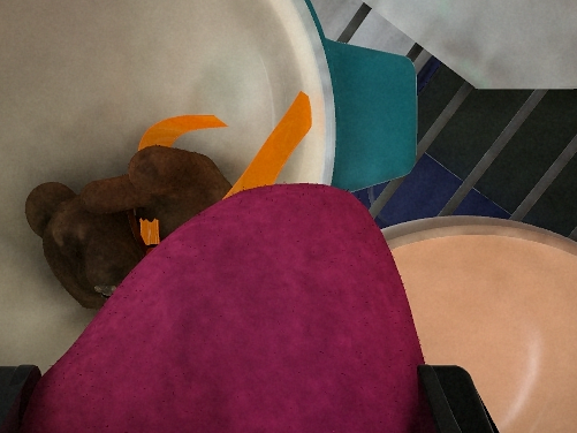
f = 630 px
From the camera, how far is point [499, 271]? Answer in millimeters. about 203 millimeters
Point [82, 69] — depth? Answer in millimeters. about 188 millimeters
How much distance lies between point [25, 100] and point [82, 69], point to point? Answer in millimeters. about 20 millimeters
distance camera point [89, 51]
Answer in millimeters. about 187 millimeters
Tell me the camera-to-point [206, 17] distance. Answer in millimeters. about 186 millimeters
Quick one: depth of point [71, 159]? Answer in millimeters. about 194 millimeters
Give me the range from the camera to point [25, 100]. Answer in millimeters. about 189 millimeters
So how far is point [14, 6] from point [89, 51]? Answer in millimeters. about 25 millimeters
